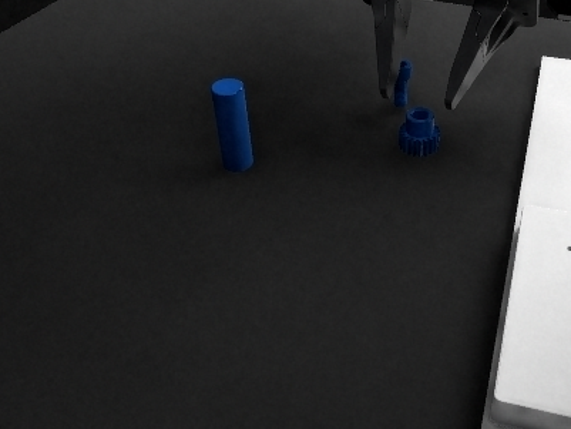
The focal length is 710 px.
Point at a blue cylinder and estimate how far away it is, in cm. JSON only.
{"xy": [232, 94], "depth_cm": 35.3}
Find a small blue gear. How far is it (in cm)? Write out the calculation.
Location: (417, 140)
Edge pixels: (419, 107), (419, 156)
Size in the image = 156 − 107 = 49 px
Physical size ≈ 2.7 cm
Distance from the camera = focal length × physical size ÷ size in the image = 710 × 2.7 ÷ 49 = 39.1 cm
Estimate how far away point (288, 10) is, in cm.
54.1
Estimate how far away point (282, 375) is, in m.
0.28
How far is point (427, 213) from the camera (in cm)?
35.4
